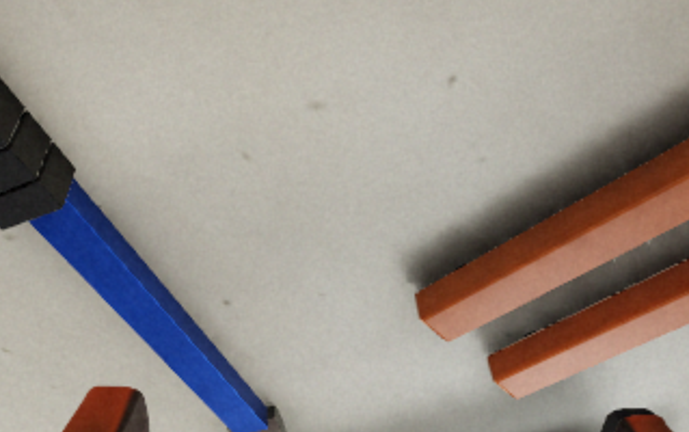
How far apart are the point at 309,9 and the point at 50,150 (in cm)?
6.2

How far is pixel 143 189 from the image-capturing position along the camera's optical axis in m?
0.151

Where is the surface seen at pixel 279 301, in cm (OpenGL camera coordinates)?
(-1.9, -2.4, -18.0)

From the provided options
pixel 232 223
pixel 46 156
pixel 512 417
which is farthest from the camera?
pixel 512 417

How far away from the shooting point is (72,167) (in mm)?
144

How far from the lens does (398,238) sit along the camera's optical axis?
16.8 cm

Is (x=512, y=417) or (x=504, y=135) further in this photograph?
(x=512, y=417)

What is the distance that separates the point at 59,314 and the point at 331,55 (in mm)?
107

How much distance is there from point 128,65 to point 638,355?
0.177 metres

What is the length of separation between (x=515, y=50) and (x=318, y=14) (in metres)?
0.041

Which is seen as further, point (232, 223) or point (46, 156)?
point (232, 223)

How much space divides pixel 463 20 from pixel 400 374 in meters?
0.118

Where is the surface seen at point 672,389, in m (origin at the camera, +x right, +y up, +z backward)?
(0.115, -0.062, -0.227)

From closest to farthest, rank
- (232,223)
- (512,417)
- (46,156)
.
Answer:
1. (46,156)
2. (232,223)
3. (512,417)

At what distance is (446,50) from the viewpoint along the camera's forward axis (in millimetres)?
136

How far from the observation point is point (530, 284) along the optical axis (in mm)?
164

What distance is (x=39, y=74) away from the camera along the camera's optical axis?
13.1cm

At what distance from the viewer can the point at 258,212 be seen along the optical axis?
0.159 m

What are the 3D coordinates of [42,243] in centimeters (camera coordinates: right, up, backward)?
(-7.6, -0.7, -15.9)

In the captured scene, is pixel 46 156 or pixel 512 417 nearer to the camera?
pixel 46 156

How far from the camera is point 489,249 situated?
0.174m

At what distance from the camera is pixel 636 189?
0.150m

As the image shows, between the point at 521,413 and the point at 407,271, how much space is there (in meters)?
0.091
